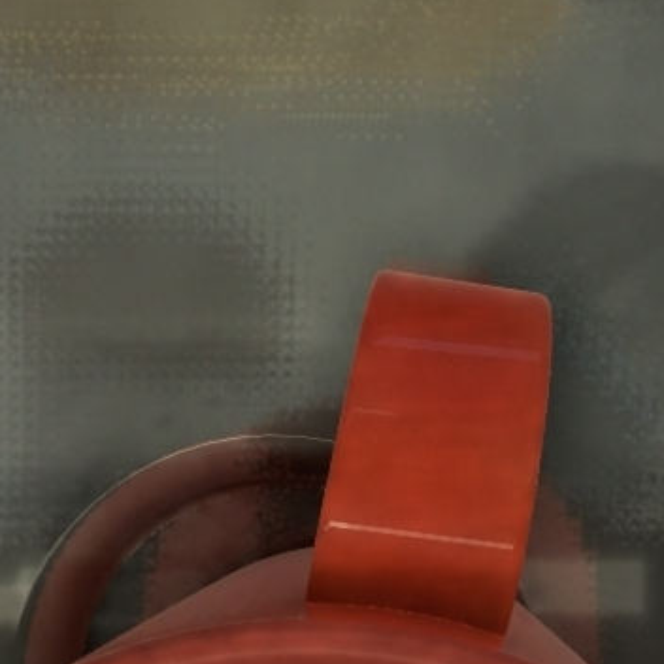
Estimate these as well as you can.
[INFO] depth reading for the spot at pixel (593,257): 0.09 metres.
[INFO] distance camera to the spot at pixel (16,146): 0.09 metres.
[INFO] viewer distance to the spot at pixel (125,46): 0.09 metres.
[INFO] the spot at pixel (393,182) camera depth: 0.09 metres.
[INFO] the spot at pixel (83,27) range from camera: 0.09 metres.
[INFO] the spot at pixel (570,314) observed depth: 0.09 metres.
